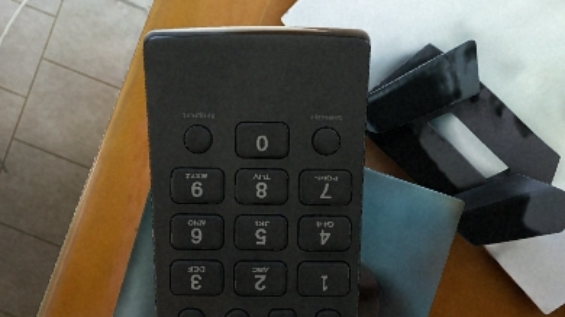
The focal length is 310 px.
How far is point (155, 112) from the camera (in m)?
0.063
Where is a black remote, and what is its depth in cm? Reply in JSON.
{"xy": [273, 188], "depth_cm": 6.3}
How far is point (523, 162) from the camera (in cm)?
21.9
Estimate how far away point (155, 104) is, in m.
0.063
